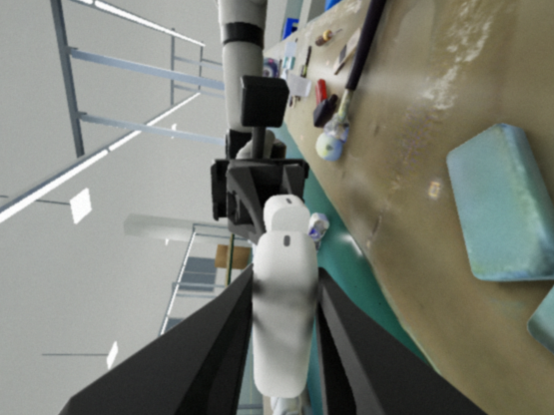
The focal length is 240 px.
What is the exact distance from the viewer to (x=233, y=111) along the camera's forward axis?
36.2cm

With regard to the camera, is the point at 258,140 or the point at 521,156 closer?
the point at 521,156

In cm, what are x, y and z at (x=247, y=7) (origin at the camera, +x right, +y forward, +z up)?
(-4.0, 32.0, 27.1)

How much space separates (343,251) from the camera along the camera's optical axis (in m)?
0.365

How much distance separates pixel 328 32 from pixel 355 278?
0.475 metres

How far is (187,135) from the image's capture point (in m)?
1.532

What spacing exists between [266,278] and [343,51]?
0.434 meters

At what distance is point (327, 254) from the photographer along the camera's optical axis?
41.8 cm

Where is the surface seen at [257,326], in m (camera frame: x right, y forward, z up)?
(-0.008, 0.105, -0.050)

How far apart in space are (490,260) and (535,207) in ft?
0.114

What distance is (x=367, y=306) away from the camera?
29.2 centimetres

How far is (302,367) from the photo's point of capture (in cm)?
11.5

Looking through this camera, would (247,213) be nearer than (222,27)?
Yes

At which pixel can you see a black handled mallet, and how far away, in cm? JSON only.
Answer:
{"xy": [330, 144], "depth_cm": 35.9}

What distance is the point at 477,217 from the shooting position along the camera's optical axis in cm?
14.2

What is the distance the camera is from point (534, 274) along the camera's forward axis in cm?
11.4

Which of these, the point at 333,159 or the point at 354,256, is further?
the point at 333,159

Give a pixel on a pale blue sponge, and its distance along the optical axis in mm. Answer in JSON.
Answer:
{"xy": [518, 238], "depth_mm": 121}

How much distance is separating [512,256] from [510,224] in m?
0.016
